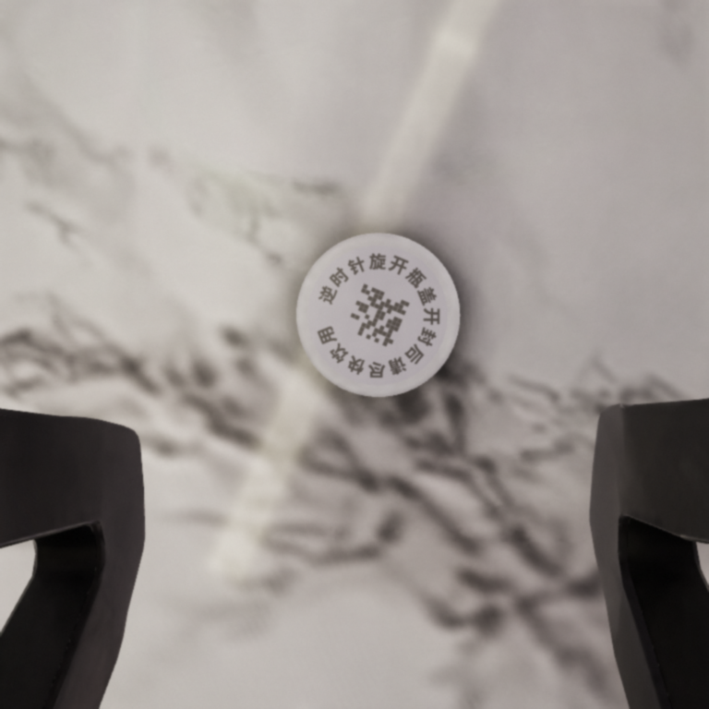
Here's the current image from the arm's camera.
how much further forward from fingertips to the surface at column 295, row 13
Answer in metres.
0.077 metres in the pointing direction.
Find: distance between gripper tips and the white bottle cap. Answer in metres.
Around 0.055 metres to the white bottle cap.
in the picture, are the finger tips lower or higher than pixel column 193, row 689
The finger tips are higher in the picture.
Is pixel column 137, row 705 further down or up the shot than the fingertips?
Pixel column 137, row 705 is further down in the shot.
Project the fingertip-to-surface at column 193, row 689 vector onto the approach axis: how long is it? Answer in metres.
The surface at column 193, row 689 is 0.056 metres ahead.
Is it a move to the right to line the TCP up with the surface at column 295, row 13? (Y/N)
N
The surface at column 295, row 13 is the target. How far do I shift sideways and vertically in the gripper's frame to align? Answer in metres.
Shift 0.010 metres to the left and 0.062 metres up.
